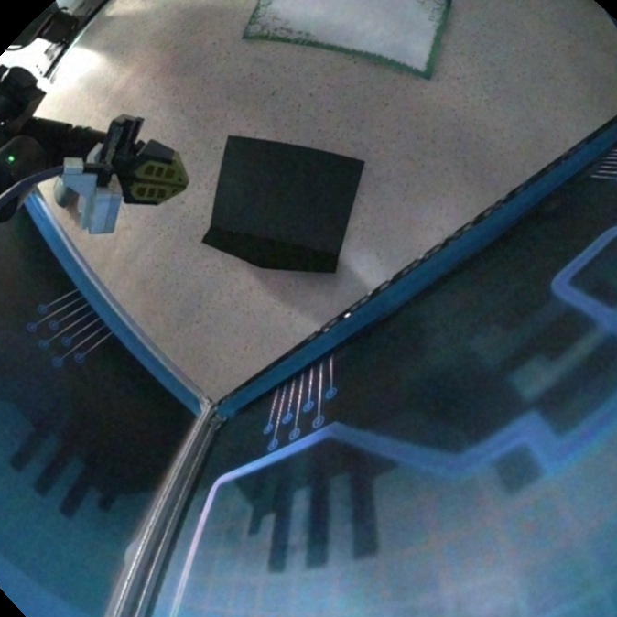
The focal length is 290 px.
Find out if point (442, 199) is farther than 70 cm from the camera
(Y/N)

N.

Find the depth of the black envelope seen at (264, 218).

35.2 cm.

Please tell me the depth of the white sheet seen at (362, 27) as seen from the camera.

24.2 cm.

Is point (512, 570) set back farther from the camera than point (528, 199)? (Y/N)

N.

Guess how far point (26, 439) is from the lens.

22.0 cm.

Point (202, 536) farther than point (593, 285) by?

9.7 cm.

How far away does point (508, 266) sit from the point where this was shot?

27.5 cm.

